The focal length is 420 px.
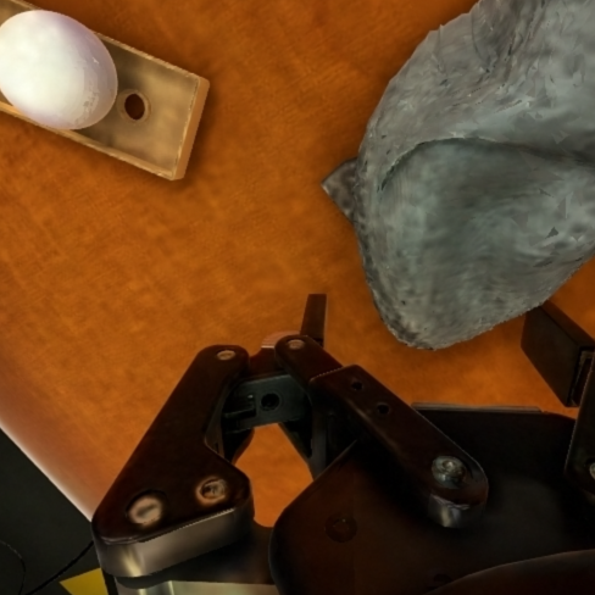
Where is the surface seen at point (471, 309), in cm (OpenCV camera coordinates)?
(5.8, 0.4, 13.7)

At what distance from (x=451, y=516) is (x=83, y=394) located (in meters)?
0.21

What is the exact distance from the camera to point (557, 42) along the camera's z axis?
7.9cm

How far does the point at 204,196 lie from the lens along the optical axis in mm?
176

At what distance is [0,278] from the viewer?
0.21 meters

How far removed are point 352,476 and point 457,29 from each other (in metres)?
0.12

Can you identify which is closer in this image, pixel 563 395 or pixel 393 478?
pixel 393 478

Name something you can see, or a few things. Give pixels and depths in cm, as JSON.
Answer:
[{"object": "white egg-shaped ball", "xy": [38, 74], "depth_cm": 13.1}]

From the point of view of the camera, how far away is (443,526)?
6.8 cm

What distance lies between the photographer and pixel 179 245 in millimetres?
185

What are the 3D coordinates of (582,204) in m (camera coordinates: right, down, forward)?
(0.064, -0.021, 0.091)

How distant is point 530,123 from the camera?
83 millimetres

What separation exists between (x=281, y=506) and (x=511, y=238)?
194mm

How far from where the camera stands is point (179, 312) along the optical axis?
7.76 inches

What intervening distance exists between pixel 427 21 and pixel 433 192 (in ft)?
0.25

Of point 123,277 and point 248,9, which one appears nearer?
point 248,9

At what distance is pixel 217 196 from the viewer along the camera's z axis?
0.573 feet

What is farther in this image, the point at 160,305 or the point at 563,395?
the point at 160,305
